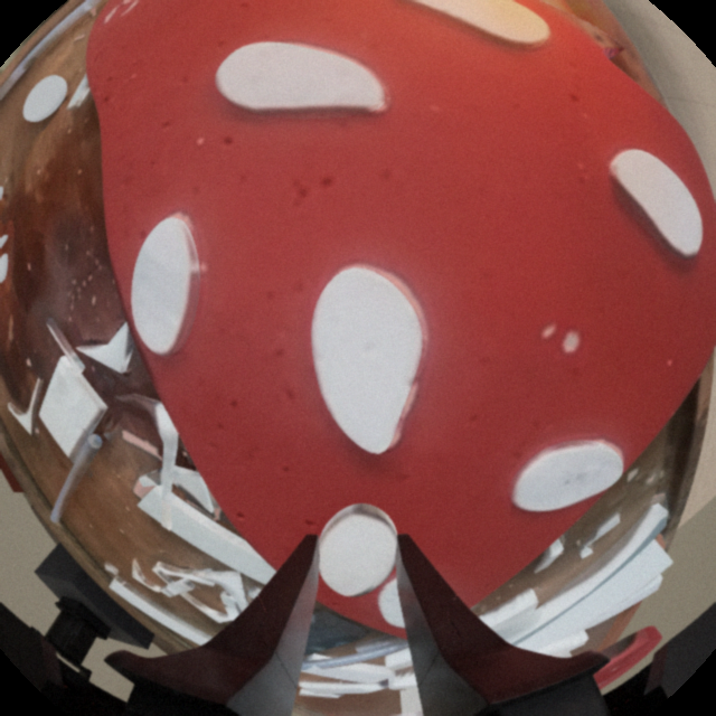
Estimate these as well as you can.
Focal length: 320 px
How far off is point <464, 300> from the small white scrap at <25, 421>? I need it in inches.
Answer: 10.2 inches
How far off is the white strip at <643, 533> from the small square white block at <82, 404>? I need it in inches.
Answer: 14.0 inches
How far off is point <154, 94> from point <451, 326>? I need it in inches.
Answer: 5.5 inches
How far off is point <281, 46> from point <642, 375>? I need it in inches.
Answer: 7.2 inches
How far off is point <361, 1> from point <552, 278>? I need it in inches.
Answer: 4.8 inches
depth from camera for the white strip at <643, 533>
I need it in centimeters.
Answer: 13.4 centimeters
